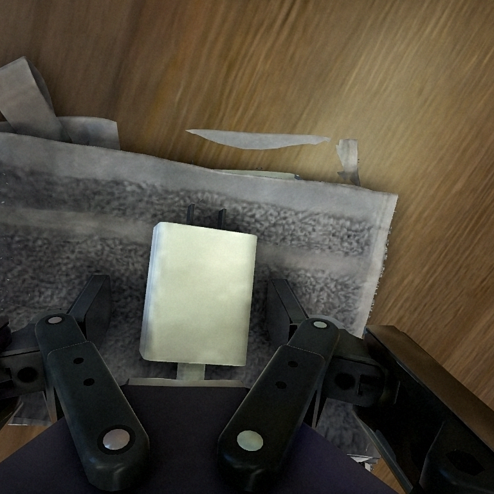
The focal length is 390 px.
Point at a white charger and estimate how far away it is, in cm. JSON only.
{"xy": [213, 318], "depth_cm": 13.6}
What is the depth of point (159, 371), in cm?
15.6
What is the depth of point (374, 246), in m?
0.159
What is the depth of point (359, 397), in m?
0.116
